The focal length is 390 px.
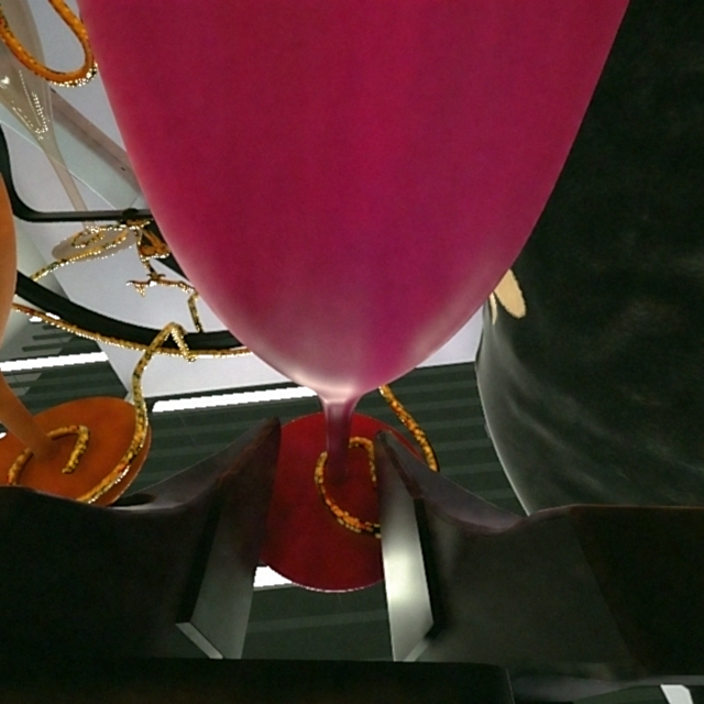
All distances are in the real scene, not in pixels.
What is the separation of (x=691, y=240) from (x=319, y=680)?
0.515 ft

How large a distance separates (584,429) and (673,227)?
0.118 meters

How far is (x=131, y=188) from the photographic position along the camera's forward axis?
460 millimetres

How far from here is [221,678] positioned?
0.082ft

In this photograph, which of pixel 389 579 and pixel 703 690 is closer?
pixel 389 579

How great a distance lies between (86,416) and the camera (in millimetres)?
186

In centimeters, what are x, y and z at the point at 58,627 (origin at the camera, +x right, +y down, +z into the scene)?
(-2.8, 2.6, 3.7)

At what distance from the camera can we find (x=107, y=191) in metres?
0.468

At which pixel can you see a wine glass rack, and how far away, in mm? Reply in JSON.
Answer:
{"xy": [122, 331], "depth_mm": 250}

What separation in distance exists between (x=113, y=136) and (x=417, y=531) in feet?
3.020

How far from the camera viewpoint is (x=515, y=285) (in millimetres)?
209

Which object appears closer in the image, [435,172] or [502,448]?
[435,172]

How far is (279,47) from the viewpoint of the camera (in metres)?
0.037

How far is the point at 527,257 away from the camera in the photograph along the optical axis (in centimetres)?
19.0

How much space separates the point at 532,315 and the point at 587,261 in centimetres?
4.7

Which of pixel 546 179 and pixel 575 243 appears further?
pixel 575 243

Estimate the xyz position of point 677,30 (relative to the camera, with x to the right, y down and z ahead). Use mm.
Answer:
(87, -86, 105)

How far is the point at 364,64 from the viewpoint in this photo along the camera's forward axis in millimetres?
37
